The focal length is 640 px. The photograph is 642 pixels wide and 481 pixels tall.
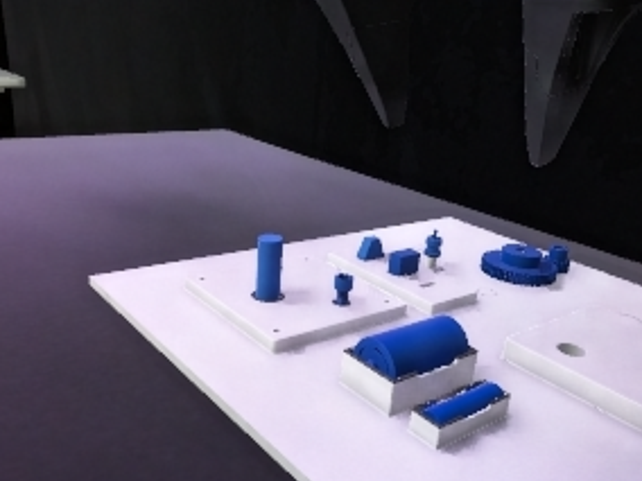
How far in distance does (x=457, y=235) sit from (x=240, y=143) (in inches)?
19.38

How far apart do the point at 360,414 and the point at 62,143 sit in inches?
28.81

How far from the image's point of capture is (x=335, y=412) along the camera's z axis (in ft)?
1.03

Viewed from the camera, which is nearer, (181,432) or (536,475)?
(536,475)

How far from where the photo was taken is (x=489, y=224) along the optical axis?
2.279 feet

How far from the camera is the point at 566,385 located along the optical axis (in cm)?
35.0

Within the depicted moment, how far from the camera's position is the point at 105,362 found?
0.36 meters

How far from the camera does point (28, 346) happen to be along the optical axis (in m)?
0.37

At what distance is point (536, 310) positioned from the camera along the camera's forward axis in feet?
1.51

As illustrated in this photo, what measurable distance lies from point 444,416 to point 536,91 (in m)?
0.15

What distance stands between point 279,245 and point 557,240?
1.215 ft

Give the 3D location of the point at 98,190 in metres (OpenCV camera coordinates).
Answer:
(-0.234, -0.050, 0.691)

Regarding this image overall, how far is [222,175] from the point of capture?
0.81 m

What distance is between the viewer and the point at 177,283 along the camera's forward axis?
0.46m

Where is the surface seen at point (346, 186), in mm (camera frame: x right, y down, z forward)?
(35, -65, 809)
